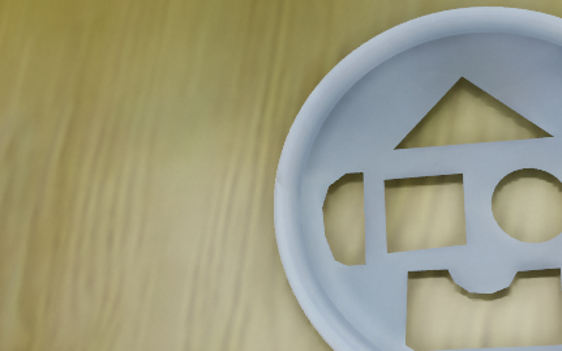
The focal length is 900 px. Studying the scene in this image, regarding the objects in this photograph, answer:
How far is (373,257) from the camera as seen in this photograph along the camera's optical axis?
40.7 centimetres

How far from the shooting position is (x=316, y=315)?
39.4cm

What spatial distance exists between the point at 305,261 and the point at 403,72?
0.104 metres

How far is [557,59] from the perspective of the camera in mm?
422

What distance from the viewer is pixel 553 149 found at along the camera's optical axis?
0.409 m

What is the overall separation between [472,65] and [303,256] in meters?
0.122

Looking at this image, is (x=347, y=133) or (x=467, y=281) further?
(x=347, y=133)

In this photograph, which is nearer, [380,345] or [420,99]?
[380,345]

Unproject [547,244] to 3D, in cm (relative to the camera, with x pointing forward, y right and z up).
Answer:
(39.6, 11.6, -3.0)

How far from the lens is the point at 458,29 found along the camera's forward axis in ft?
1.419

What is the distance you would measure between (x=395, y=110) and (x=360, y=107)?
1.7 cm

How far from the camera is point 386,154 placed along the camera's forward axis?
0.422m

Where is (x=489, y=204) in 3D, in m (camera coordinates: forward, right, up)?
(0.406, 0.094, -0.013)

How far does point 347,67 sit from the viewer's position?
0.430m

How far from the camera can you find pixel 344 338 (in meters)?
0.389

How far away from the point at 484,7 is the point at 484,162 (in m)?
0.076
